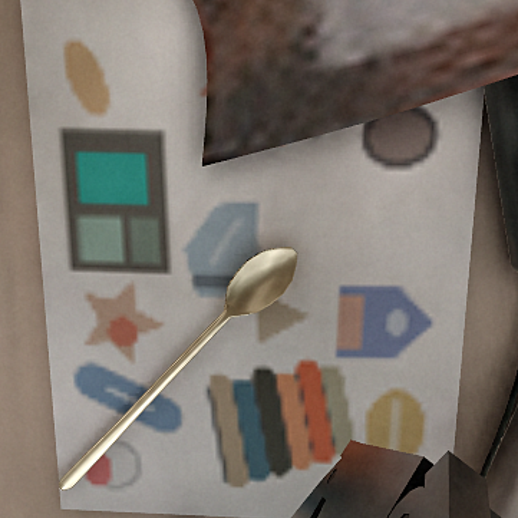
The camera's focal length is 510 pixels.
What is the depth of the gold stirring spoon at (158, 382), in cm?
21.1
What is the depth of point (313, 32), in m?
0.172
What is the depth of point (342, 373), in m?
0.206
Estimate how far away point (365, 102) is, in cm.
16.4
